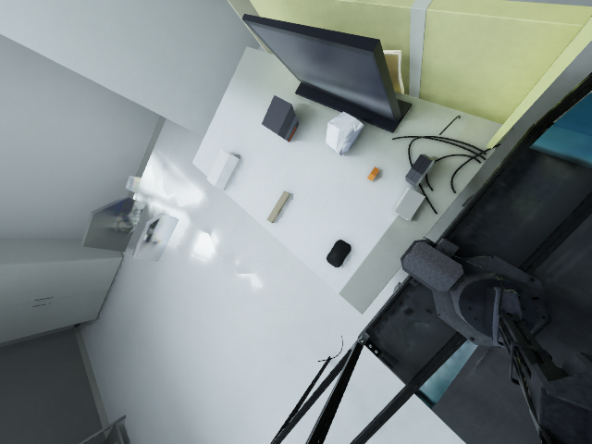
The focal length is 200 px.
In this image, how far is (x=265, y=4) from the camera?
0.709 meters

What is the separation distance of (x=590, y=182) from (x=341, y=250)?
0.590 m

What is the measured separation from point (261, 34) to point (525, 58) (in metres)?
0.640

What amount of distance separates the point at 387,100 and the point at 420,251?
407 millimetres

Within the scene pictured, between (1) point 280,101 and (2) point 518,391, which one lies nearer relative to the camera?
(2) point 518,391

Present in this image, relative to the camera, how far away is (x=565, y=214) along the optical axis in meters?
0.472

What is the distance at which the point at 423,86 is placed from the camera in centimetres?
63.2

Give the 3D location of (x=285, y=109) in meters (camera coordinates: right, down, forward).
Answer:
(-0.039, -0.414, 0.751)

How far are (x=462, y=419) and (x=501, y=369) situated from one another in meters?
0.168

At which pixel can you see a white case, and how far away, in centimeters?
(225, 174), 98.3 centimeters

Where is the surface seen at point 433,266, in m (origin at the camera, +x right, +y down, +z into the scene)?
(0.345, 0.113, 0.512)

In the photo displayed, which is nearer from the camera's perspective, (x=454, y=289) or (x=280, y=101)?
(x=454, y=289)

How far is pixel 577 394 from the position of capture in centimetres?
14.5

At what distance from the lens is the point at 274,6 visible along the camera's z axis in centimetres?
69.0

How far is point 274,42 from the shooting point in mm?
603

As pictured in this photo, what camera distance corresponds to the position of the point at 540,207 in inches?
19.36

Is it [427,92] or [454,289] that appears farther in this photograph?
[427,92]

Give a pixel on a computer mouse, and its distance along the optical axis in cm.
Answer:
[339, 248], 70.5 cm

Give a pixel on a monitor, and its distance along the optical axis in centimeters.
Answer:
[332, 80], 63.0 centimeters

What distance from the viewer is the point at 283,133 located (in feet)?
2.608
